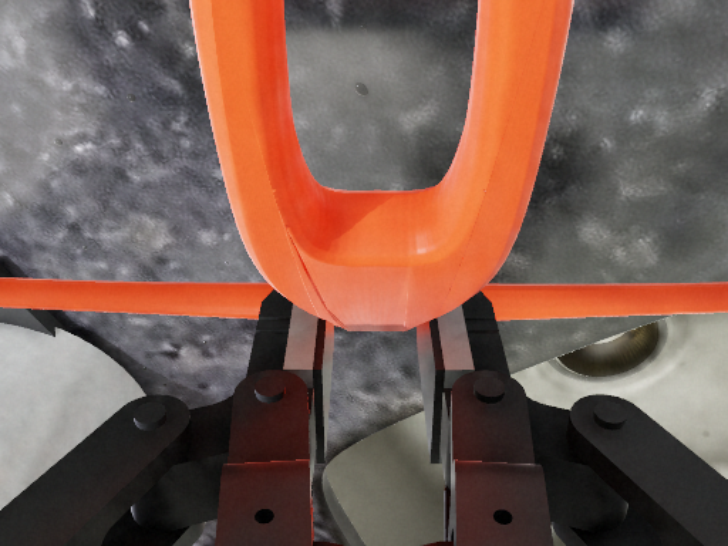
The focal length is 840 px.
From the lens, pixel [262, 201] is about 89 mm away.
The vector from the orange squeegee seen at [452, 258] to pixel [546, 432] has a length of 46 mm.
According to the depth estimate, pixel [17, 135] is 349 mm from the camera.
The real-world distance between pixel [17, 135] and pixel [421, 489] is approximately 490 mm.
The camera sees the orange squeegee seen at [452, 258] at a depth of 104 mm.
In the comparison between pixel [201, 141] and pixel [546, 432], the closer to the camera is pixel [546, 432].
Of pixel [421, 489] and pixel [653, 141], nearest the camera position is pixel [653, 141].
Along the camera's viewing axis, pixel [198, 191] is 361 mm out.
